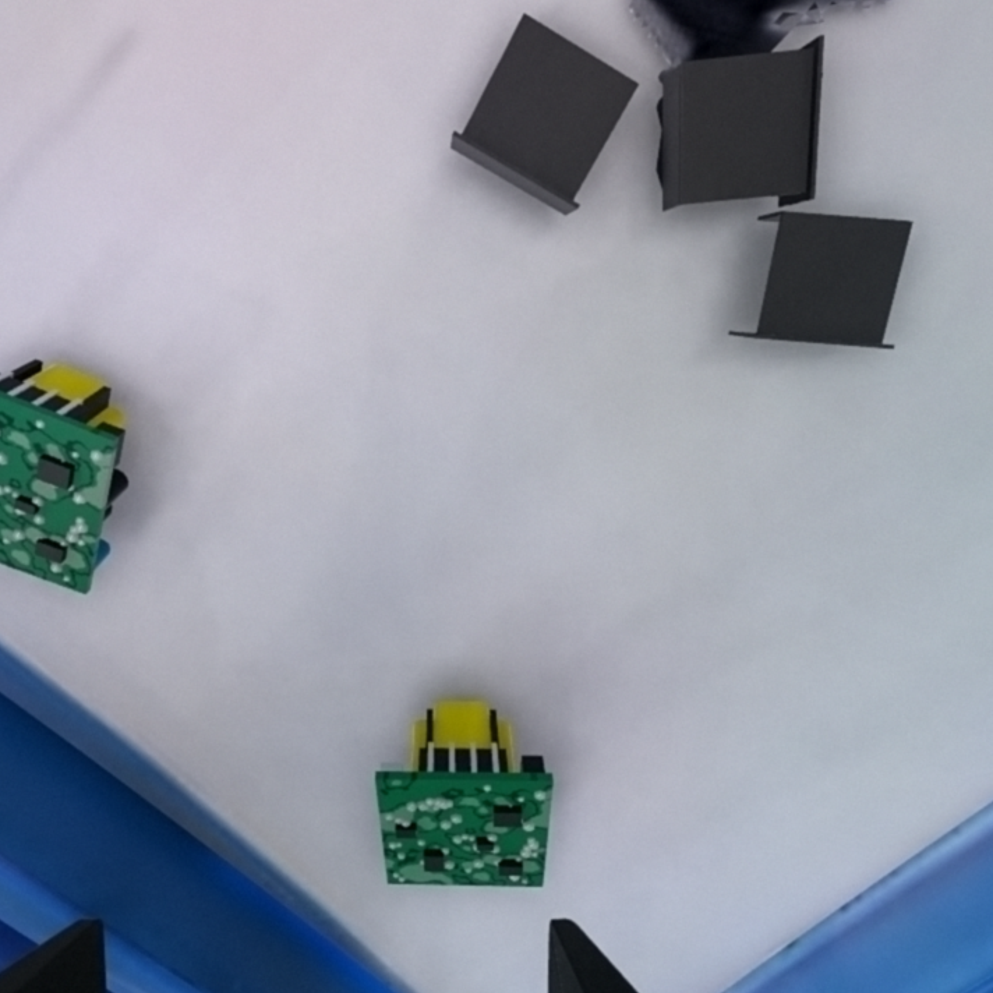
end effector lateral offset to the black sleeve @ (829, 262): 3.1 inches to the right
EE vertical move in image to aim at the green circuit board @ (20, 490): Up
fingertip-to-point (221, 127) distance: 5.1 inches
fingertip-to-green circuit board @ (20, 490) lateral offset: 2.2 inches to the left
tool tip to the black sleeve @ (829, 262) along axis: 1.2 inches
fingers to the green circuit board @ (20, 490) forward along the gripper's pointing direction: 1.2 inches
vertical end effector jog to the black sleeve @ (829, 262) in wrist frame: 3.8 inches up
